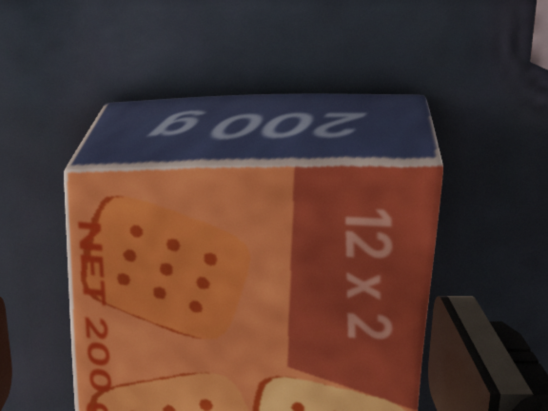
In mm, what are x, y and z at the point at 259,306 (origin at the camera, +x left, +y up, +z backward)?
(3, -23, -179)

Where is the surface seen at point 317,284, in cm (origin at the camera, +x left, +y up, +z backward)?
(-1.0, -1.7, -17.6)

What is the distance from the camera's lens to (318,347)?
0.594ft

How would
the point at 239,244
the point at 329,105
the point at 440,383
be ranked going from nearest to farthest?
1. the point at 440,383
2. the point at 239,244
3. the point at 329,105

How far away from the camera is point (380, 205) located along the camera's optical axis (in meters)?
0.168

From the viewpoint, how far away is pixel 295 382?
0.185 metres

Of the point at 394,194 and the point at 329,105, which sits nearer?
the point at 394,194

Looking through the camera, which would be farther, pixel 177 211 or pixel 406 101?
pixel 406 101

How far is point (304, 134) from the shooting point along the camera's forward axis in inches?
7.15

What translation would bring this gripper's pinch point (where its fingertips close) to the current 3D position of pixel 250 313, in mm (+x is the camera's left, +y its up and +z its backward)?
(-6, 0, -14)

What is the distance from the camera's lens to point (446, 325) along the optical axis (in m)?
0.150

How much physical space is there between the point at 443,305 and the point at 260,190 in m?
0.045

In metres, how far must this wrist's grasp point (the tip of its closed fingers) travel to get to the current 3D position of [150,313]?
0.024

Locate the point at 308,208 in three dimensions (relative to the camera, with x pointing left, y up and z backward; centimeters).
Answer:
(-0.7, -0.1, -17.0)

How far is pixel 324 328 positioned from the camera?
179 millimetres

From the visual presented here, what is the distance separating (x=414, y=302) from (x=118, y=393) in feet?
0.243

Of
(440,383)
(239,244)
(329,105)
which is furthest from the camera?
(329,105)

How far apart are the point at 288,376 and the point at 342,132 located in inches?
2.25

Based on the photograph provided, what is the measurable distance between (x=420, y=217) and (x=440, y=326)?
0.082ft

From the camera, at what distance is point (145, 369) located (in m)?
0.188

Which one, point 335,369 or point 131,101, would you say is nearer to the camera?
point 335,369

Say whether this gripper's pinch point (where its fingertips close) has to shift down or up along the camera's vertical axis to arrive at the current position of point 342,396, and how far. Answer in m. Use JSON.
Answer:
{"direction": "down", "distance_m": 0.019}

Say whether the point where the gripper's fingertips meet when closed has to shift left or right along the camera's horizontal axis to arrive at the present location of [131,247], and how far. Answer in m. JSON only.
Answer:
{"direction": "left", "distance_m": 0.021}

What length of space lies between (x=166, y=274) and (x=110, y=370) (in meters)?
0.030

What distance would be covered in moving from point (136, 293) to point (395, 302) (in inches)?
2.29

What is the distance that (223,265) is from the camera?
17.7 cm

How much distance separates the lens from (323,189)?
0.168m
